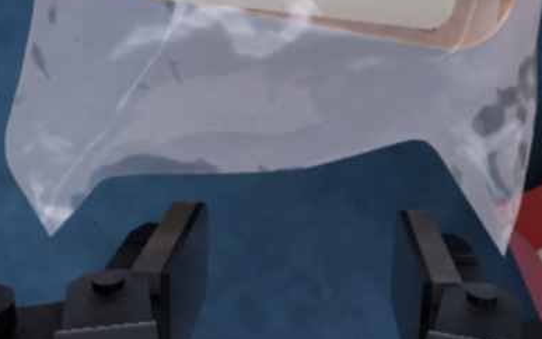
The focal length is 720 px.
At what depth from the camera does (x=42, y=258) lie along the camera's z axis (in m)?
0.33

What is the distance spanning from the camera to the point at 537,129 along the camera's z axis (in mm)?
299

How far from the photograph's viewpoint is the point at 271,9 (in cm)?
10.9

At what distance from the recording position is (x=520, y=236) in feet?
0.74

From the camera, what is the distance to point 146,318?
104 millimetres

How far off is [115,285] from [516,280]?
0.791ft

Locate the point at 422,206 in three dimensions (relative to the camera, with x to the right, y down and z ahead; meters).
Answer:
(0.066, 0.016, 0.308)

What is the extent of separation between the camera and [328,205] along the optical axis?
312mm

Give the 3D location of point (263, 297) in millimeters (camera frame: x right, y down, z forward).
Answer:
(-3, 56, 321)

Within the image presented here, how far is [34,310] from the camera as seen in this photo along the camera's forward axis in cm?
11.6

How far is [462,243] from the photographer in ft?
0.47

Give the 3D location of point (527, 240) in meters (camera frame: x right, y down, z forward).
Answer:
(0.079, 0.022, 0.217)

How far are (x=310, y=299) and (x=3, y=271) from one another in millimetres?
135

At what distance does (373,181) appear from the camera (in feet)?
1.01
